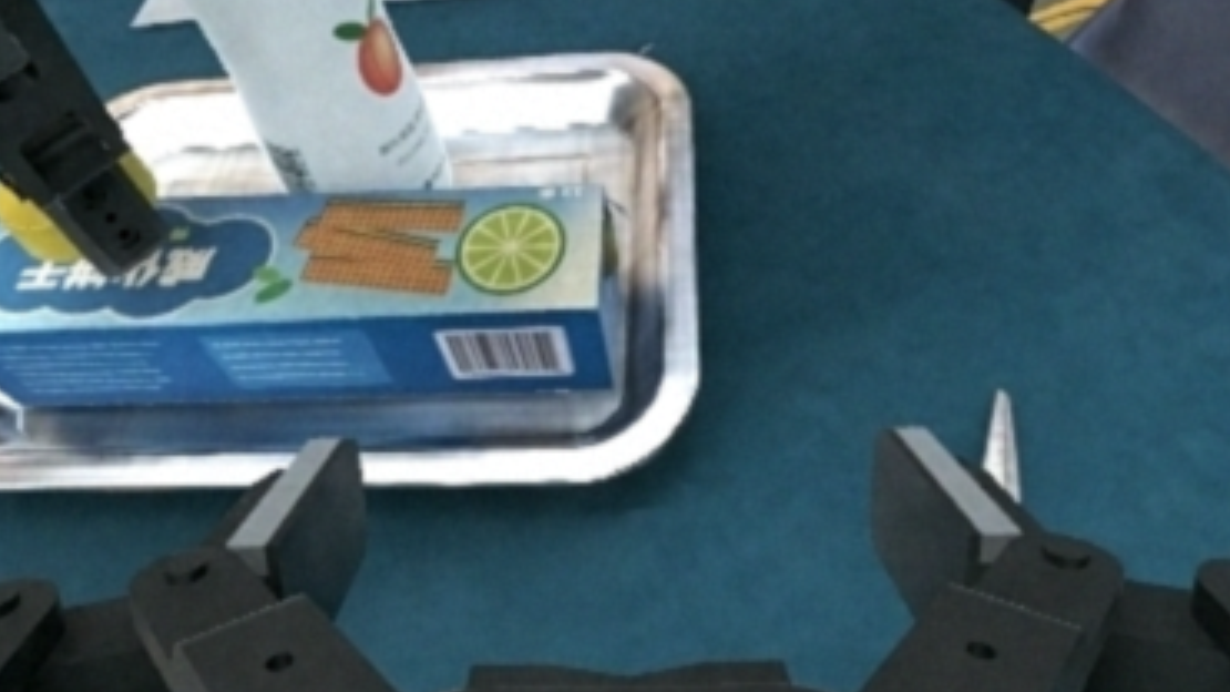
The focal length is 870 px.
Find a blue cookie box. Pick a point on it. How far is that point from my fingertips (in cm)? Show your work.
Where the fingertips would meet: at (616, 471), depth ≈ 15.2 cm
Blue cookie box: at (254, 274), depth ≈ 26.8 cm
Forward = object depth - fingertip depth = 26.8 - 15.2 = 11.6 cm
Right of the fingertips ≈ -10.8 cm
Down from the fingertips ≈ -4.0 cm
Distance = √(forward² + right² + down²) = √(11.6² + (-10.8)² + (-4.0)²) = 16.3 cm
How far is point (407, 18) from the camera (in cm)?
42.0
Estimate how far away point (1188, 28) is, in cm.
47.8
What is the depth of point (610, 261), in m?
0.255
